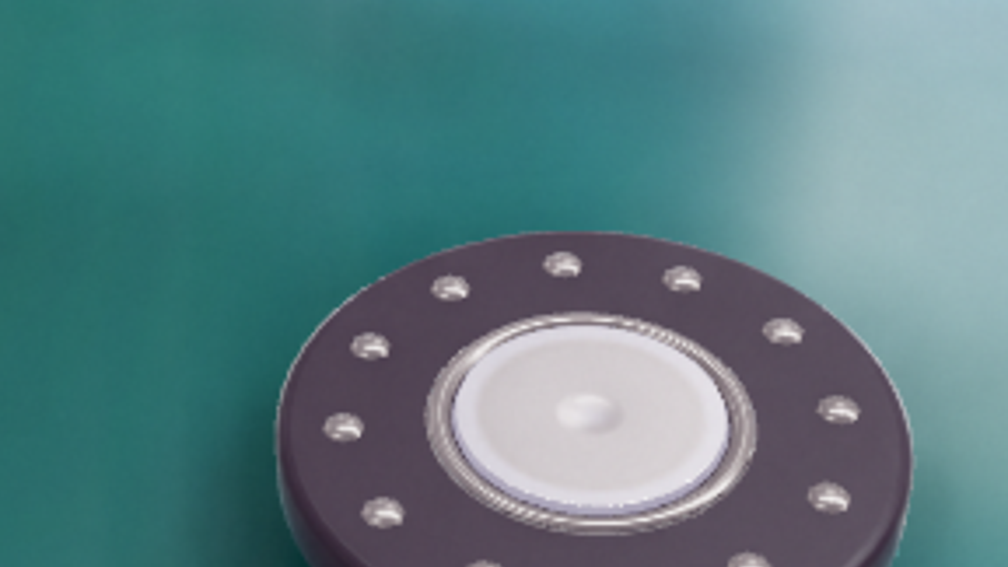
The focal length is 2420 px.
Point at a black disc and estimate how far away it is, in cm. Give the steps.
Location: (719, 484)
Edge pixels: (277, 465), (913, 465)
Size in the image = 913 - 277 = 636 px
Actual size ~ 4.1 cm
Depth = focal length * actual size / size in the image = 2420 * 4.1 / 636 = 15.6 cm
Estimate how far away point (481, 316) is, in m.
0.170
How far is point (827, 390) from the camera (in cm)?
16.2
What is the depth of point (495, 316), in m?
0.170
